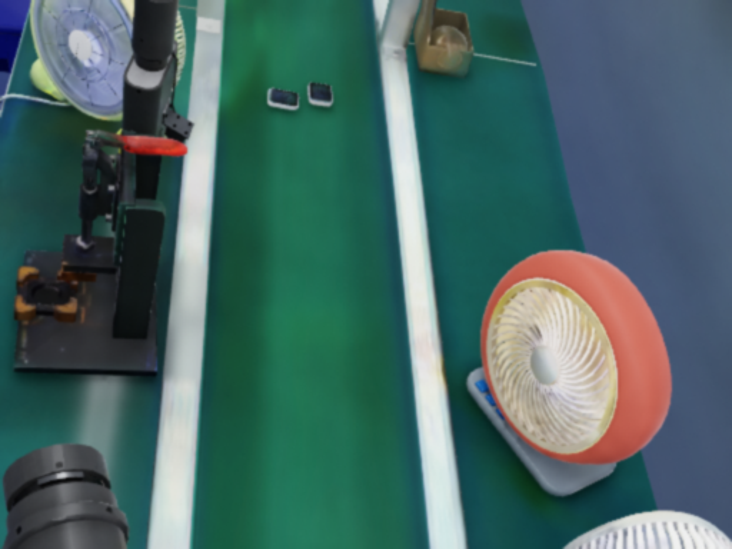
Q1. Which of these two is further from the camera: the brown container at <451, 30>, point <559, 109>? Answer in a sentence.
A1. That would be point <559, 109>.

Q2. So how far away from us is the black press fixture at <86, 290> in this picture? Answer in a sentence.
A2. It's 132 cm away.

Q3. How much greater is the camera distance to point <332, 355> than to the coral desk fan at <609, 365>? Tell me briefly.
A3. 20 cm more distance.

